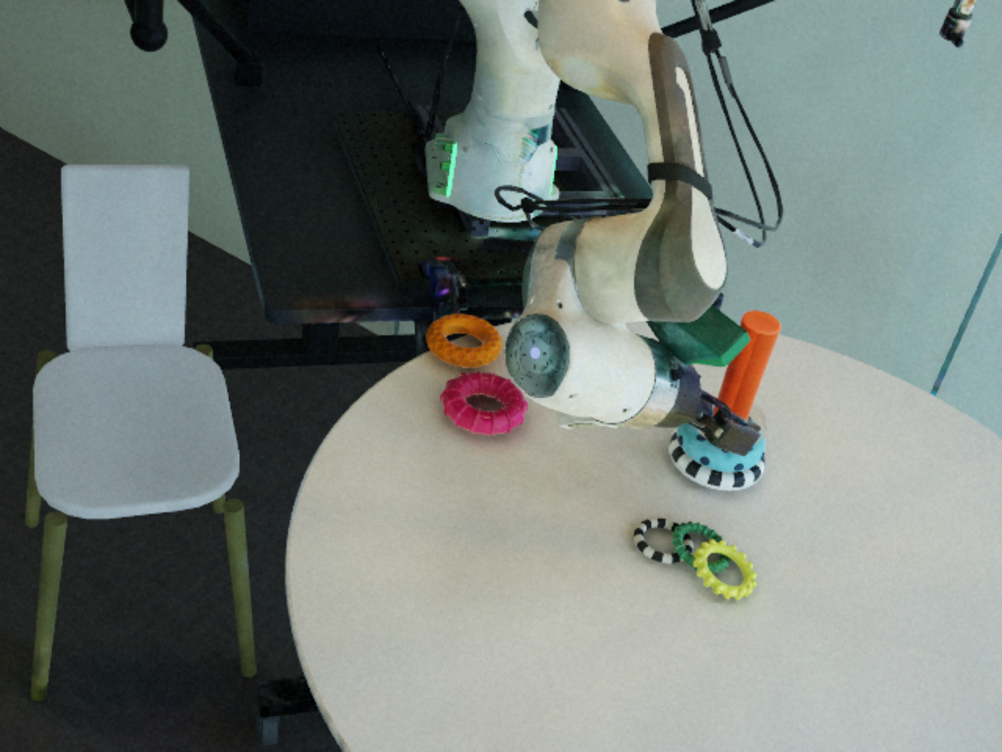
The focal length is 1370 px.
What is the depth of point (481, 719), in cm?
117.5
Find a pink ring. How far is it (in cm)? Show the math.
Location: (467, 420)
Opposite edges: (439, 395), (527, 411)
Span in the image = √((527 − 439)² + (411 − 395)²) = 89 px
Physical span ≈ 9.7 cm
Distance from the camera = focal length × physical span / span in the image = 1370 × 9.7 / 89 = 149.3 cm
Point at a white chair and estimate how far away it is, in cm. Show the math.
Location: (122, 221)
Opposite edges: (31, 434), (231, 418)
Span in the image = √((231 − 31)² + (434 − 418)²) = 201 px
Physical span ≈ 32.8 cm
Distance from the camera = focal length × physical span / span in the image = 1370 × 32.8 / 201 = 223.6 cm
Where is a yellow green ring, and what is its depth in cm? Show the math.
Location: (711, 547)
Opposite edges: (698, 548), (751, 590)
Span in the image = √((751 − 698)² + (590 − 548)²) = 68 px
Physical span ≈ 6.5 cm
Distance from the camera = focal length × physical span / span in the image = 1370 × 6.5 / 68 = 131.0 cm
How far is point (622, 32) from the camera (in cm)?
121.2
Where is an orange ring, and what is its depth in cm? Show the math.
Location: (472, 325)
Opposite edges: (427, 333), (500, 348)
Span in the image = √((500 − 427)² + (348 − 333)²) = 75 px
Physical span ≈ 8.6 cm
Distance from the camera = focal length × physical span / span in the image = 1370 × 8.6 / 75 = 157.1 cm
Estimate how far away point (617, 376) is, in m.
1.198
